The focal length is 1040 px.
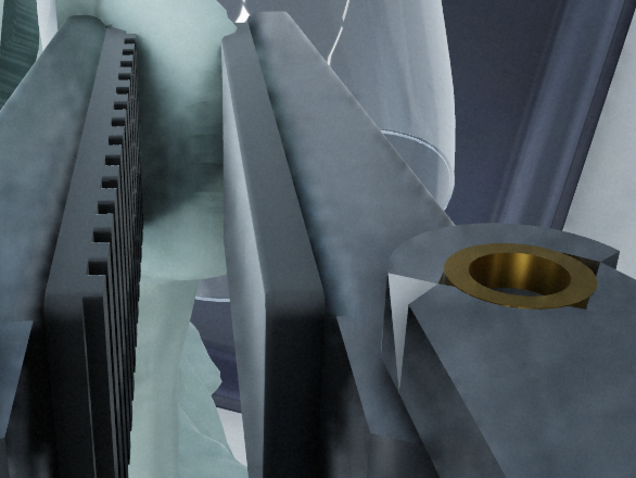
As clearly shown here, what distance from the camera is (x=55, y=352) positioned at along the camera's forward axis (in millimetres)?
52

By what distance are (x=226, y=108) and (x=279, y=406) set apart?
45 millimetres

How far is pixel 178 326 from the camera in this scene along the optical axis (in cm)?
12.7

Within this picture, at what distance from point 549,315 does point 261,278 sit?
0.019 meters

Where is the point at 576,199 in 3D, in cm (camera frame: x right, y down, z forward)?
(13.7, -2.0, 57.8)

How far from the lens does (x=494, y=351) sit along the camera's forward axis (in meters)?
0.038

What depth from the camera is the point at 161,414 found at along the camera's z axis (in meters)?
0.130

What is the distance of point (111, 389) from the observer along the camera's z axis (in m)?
0.056

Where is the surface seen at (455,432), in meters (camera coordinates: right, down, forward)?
(0.005, 0.007, 0.035)

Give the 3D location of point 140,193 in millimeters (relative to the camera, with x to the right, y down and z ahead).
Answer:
(-18, -5, 105)

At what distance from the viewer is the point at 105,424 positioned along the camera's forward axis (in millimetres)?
55

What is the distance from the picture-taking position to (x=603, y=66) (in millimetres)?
544

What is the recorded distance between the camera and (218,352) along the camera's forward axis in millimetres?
551

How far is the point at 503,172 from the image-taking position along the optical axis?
568 mm

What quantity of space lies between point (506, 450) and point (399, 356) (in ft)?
0.035
